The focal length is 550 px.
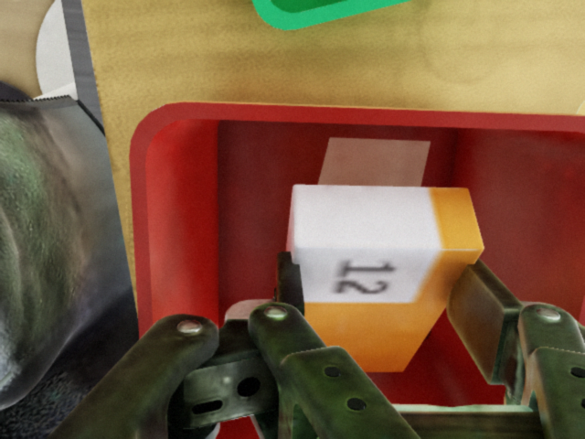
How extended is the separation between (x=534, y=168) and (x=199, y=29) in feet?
0.45

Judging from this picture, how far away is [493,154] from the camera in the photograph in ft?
0.67

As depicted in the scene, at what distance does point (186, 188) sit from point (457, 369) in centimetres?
14.1

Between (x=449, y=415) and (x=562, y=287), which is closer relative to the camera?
(x=449, y=415)

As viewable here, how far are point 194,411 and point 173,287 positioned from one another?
0.209 feet

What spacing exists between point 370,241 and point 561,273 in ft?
0.21

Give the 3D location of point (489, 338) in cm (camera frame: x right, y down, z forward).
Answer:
(5.0, 3.0, 13.8)

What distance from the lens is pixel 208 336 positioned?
0.364 ft

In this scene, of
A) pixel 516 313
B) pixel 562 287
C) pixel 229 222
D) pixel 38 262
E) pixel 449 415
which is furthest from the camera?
pixel 38 262

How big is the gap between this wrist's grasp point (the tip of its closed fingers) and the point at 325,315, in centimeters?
2.1

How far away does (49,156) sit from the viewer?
0.37 meters

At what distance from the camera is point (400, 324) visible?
18.7 centimetres

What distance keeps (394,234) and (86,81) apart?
0.68m

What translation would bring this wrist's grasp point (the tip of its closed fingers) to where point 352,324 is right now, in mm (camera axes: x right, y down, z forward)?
(-5, 17, 15)

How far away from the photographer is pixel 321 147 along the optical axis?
0.23 metres

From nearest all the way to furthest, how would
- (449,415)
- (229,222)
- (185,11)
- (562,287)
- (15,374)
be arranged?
(449,415), (562,287), (185,11), (229,222), (15,374)

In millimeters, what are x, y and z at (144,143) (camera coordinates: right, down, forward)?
(-37, -19, 137)

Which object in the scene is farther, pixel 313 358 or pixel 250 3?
pixel 250 3

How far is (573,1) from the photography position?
0.22 metres

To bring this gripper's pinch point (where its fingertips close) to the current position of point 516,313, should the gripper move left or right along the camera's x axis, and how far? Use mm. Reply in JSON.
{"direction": "right", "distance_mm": 29}

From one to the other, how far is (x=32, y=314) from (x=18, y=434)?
8.2 cm

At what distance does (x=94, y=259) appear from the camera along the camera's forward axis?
0.39 m

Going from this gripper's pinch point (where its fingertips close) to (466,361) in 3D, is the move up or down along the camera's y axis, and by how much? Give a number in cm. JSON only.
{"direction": "down", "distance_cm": 4.1}

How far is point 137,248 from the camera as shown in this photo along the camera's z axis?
0.14 m

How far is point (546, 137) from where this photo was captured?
0.17m

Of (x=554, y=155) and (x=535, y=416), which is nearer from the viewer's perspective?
(x=535, y=416)

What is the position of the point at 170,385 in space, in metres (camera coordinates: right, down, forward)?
(-0.022, 0.030, 0.098)
